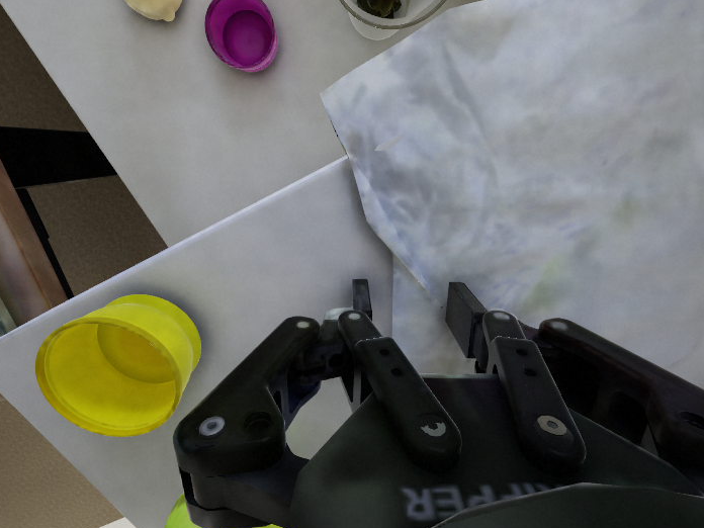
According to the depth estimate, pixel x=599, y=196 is 15.4 centimetres from the camera.
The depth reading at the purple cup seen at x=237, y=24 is 30.8 centimetres.
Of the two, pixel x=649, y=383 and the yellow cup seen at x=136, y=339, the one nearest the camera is pixel x=649, y=383.
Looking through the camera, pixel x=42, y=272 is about 42.9 centimetres away.
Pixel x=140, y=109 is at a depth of 33.4 centimetres.
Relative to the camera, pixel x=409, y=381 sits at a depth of 8.5 centimetres.
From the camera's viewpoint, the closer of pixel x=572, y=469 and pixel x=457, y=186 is pixel x=572, y=469.
